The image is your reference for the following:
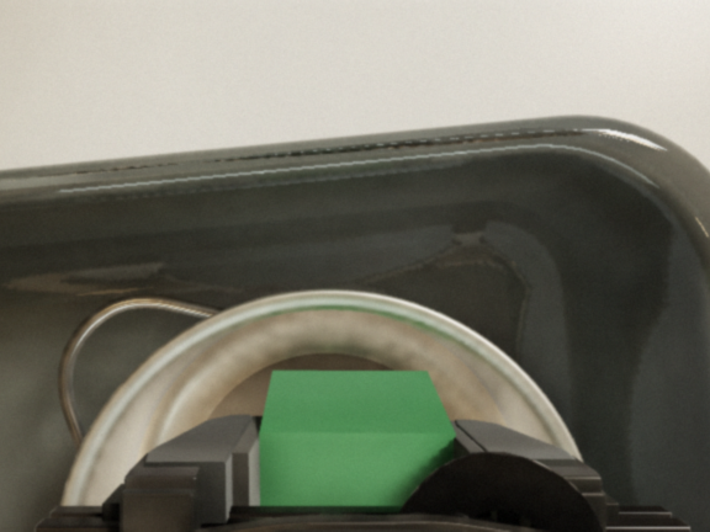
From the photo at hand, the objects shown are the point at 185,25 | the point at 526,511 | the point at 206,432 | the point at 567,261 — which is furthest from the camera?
the point at 567,261

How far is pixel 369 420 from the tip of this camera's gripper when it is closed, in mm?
19

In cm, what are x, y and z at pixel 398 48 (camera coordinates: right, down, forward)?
(0.9, -4.7, 15.9)

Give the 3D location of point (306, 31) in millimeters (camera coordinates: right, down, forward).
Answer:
(-11, -51, 159)

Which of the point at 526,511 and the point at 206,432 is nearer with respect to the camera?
the point at 526,511

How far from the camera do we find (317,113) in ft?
0.52

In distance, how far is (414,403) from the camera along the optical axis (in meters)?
0.15

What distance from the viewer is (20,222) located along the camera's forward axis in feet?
0.55

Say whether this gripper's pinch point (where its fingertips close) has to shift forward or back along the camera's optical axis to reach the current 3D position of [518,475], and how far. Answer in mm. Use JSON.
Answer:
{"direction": "back", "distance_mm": 53}

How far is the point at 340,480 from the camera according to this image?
0.14 m

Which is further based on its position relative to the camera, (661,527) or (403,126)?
(403,126)

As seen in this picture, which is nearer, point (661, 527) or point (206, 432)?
point (661, 527)

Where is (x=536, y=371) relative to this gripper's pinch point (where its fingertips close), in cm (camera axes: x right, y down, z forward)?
(5.3, -1.3, 5.9)

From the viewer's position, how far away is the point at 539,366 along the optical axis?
0.22 meters

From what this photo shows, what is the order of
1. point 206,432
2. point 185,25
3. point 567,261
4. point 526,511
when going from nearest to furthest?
point 526,511 < point 206,432 < point 185,25 < point 567,261

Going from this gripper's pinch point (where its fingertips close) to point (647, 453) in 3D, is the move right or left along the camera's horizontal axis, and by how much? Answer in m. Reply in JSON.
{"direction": "right", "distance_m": 0.072}

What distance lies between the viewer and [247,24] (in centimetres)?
15.8

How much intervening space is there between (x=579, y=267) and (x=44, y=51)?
0.14 metres

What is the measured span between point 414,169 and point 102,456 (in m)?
0.10

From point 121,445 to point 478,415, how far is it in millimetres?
100

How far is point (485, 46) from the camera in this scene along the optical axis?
160mm

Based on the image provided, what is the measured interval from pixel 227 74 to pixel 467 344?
3.12 inches

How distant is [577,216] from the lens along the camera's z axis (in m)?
0.19

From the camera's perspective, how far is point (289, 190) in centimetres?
16.4

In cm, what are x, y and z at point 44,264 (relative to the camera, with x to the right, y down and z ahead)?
(-8.8, -0.1, 20.7)

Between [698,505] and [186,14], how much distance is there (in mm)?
157

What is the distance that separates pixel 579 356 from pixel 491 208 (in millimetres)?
48
